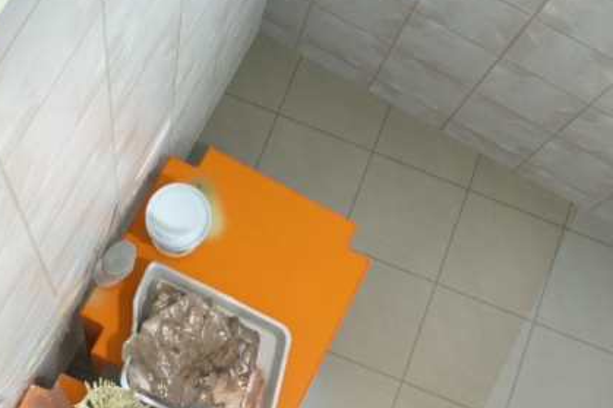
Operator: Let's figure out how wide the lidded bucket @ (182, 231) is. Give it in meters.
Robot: approx. 0.19 meters
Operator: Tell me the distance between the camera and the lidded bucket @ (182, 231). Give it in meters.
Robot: approx. 3.06 meters
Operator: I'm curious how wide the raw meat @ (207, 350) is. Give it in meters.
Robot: approx. 0.34 meters
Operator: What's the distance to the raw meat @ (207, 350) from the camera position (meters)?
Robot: approx. 3.08 meters
